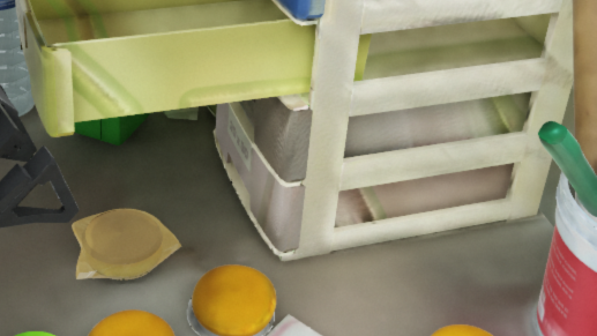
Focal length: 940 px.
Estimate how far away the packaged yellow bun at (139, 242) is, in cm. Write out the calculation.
Real span ≈ 10.2 cm
Edge pixels: (81, 247), (177, 239)
Span in pixels = √((177 - 81)² + (247 - 239)²) = 96 px
Depth = focal length · real span / span in pixels = 940 · 10.2 / 96 = 99.9 cm
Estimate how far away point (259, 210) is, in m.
1.054
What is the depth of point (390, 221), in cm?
105.4
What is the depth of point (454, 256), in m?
1.053
